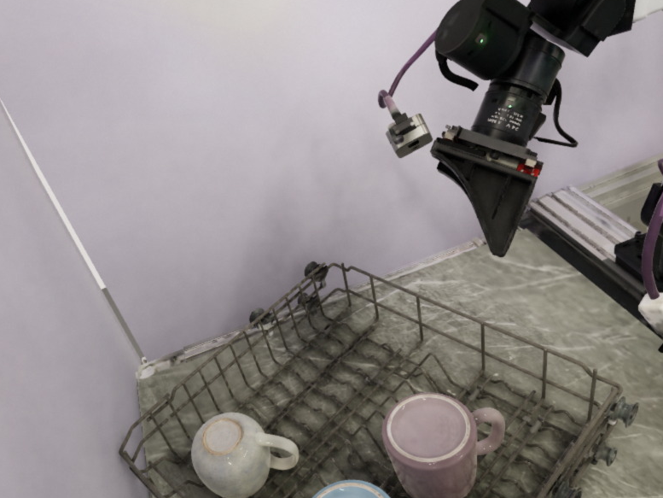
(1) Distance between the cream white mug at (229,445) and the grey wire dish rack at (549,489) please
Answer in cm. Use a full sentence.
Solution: Going straight from the cream white mug at (229,445) to the grey wire dish rack at (549,489) covers 34.9 cm.
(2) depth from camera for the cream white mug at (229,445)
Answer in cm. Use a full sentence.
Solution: From the viewpoint of this photo, the cream white mug at (229,445) is 71.1 cm away.
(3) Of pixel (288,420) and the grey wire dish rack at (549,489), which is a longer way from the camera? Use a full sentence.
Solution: Of pixel (288,420) and the grey wire dish rack at (549,489), the camera is farther from pixel (288,420).
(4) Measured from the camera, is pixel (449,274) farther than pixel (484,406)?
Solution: Yep.
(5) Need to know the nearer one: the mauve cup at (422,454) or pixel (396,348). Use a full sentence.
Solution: Of the mauve cup at (422,454) and pixel (396,348), the one in front from the camera's view is the mauve cup at (422,454).
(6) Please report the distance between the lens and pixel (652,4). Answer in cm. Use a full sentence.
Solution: From the viewpoint of this photo, pixel (652,4) is 60.2 cm away.
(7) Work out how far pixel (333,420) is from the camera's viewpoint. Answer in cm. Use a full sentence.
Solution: The depth of pixel (333,420) is 82.3 cm.
